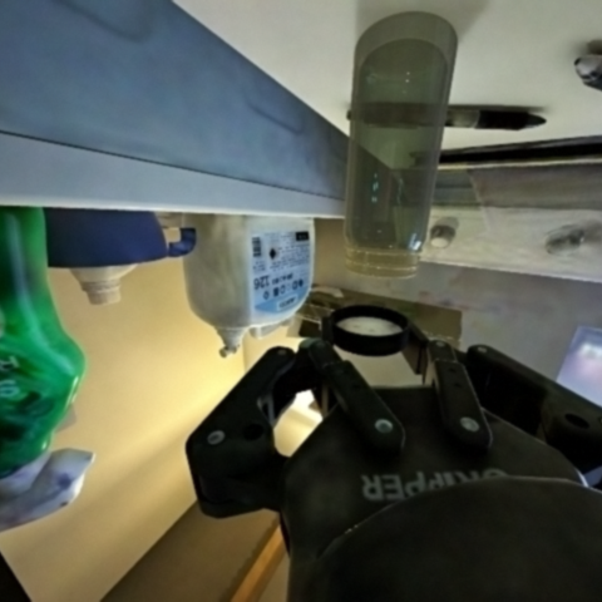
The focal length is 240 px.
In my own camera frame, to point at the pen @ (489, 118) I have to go up.
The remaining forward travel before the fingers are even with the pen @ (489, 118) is 4.3 centimetres.
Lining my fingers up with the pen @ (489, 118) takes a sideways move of 9.0 centimetres right.
